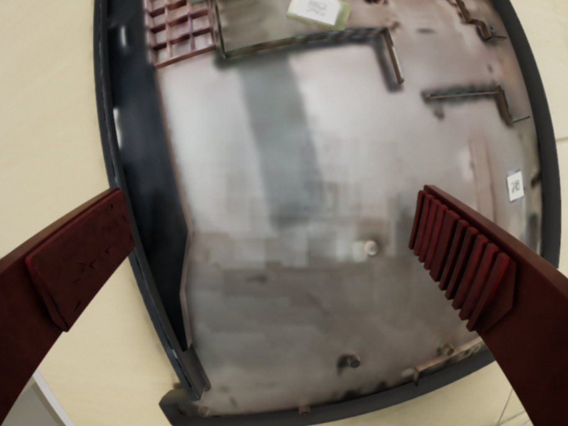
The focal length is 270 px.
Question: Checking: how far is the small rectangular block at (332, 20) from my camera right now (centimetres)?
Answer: 9.4 centimetres.

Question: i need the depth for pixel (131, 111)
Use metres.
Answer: 0.094 metres.

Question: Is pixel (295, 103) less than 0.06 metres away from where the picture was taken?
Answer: No.

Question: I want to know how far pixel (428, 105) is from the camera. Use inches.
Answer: 4.0 inches.

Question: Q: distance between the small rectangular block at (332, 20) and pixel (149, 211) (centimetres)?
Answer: 11.1 centimetres.

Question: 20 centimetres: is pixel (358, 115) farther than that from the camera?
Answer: No.

